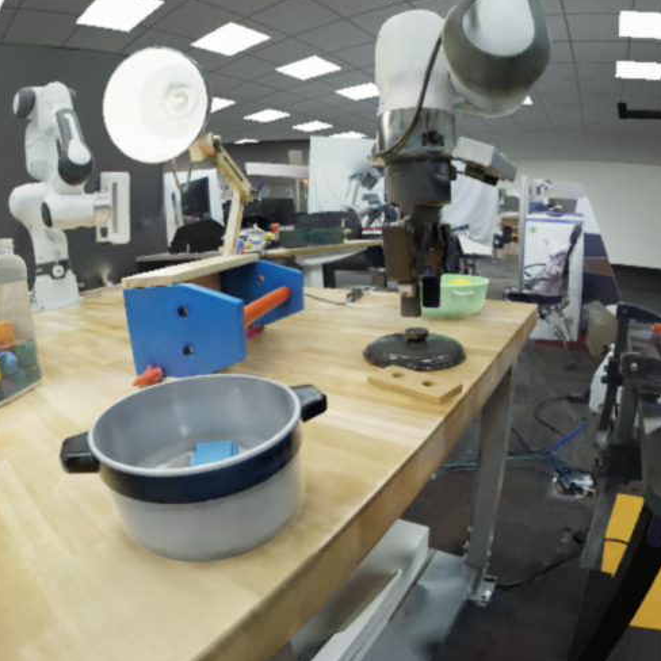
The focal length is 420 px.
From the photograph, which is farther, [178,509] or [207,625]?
[178,509]

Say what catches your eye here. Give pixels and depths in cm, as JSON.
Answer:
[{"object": "lamp", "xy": [137, 98], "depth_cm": 48.0}, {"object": "small wooden plate", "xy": [416, 381], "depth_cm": 38.6}, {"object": "grey pot", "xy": [148, 439], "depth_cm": 26.0}, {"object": "black pot lid", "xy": [384, 351], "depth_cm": 46.1}]

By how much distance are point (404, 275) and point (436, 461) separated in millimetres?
187

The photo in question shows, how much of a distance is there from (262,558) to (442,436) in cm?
18.9

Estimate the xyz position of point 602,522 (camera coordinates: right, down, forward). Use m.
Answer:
(0.288, 0.206, 0.343)

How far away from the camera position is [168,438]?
272 mm

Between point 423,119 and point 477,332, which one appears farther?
point 477,332

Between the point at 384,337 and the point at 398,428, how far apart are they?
0.682 feet

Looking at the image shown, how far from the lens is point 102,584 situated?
161 mm

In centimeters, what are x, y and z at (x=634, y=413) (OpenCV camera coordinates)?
(29.0, 7.9, 31.6)

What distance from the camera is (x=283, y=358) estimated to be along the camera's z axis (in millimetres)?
507

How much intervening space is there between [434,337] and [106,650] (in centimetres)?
45.6

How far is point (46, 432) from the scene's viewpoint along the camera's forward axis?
1.053 ft

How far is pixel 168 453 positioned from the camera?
27.3cm

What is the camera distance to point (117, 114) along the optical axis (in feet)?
1.518

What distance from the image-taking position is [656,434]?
0.828ft

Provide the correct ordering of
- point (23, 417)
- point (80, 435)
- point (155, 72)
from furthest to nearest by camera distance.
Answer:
point (155, 72) > point (23, 417) > point (80, 435)

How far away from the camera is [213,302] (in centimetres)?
39.3
